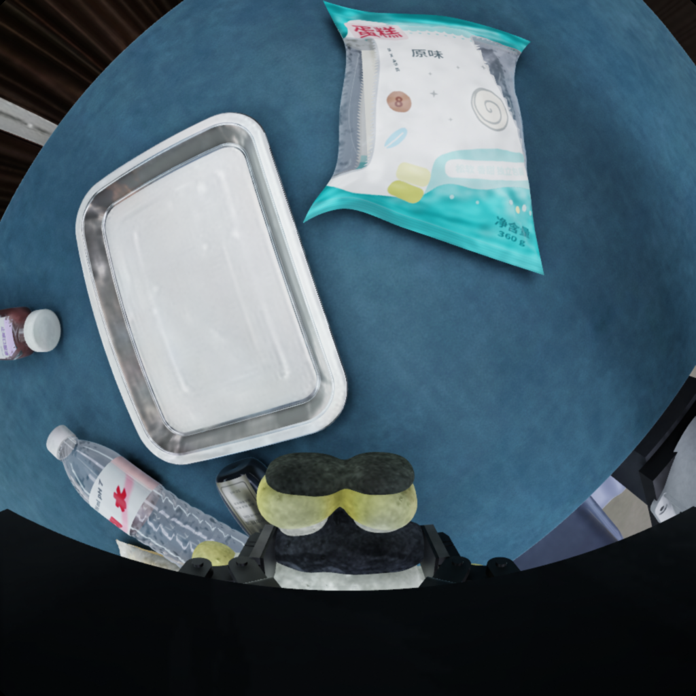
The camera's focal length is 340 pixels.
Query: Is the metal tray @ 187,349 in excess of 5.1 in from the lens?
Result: Yes.
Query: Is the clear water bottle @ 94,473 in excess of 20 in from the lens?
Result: No.
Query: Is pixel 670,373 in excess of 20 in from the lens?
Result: No.
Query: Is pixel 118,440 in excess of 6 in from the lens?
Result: Yes.
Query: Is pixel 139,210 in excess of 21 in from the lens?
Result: No.
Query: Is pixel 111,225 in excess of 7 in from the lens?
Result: Yes.
